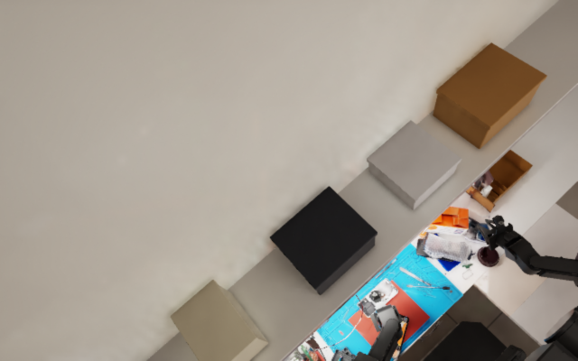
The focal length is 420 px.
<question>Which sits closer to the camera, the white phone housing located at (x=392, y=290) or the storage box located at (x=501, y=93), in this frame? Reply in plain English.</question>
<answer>The storage box.</answer>
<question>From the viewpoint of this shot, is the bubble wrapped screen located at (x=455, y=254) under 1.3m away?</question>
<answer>no</answer>
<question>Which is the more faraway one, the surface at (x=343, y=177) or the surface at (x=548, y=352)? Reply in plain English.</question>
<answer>Looks like the surface at (x=343, y=177).</answer>
